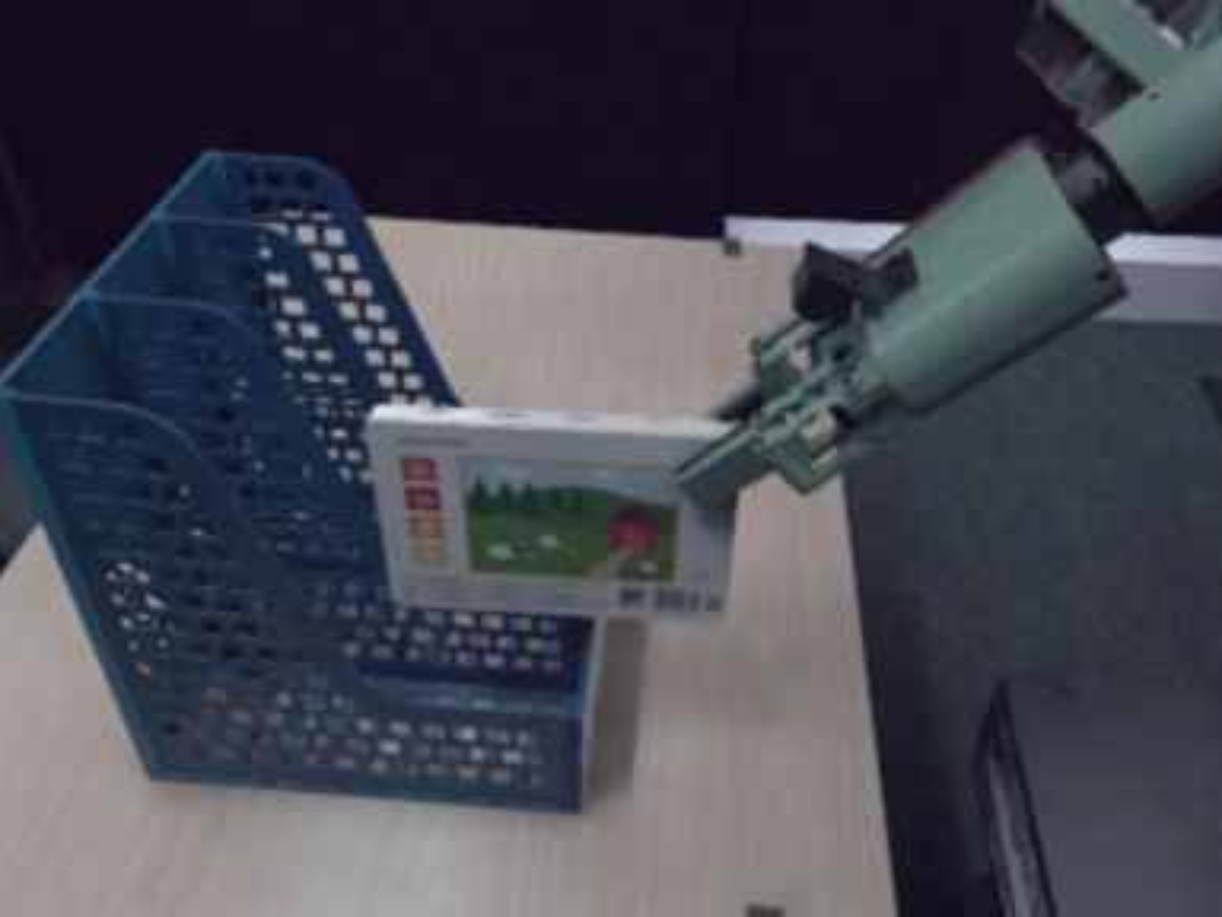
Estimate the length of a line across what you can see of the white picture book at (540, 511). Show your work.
Physical size ≈ 17.9 cm
Endpoints: (375, 502), (734, 522)
Apparent size = sqrt((734 - 375)^2 + (522 - 502)^2) = 360 px
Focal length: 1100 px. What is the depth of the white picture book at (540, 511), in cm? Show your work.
Distance = focal length * physical size / apparent size = 1100 * 17.9 / 360 = 54.7 cm
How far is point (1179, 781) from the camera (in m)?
0.991
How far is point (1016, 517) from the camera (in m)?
1.835
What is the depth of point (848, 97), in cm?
216.6
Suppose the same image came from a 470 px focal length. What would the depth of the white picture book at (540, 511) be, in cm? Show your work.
Distance = focal length * physical size / apparent size = 470 * 17.9 / 360 = 23.4 cm
